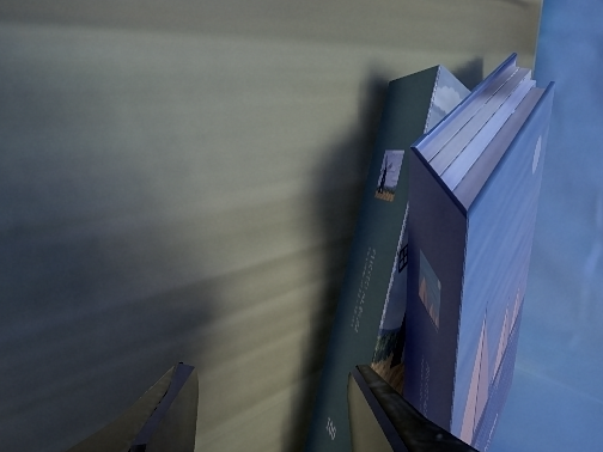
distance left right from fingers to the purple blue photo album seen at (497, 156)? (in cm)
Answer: About 7.5 cm right.
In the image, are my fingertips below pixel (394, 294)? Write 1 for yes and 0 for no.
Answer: 1.
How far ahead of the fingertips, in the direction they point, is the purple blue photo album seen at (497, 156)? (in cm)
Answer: About 7.2 cm, forward only.
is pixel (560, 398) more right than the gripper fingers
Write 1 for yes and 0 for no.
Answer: 1
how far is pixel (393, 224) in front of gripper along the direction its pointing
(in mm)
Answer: I'd say 77 mm.
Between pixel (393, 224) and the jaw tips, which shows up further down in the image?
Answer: The jaw tips are further down in the image.
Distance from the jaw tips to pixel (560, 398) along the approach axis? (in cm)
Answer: Around 13.9 cm forward.
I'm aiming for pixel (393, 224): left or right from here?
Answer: From what I can see, right.
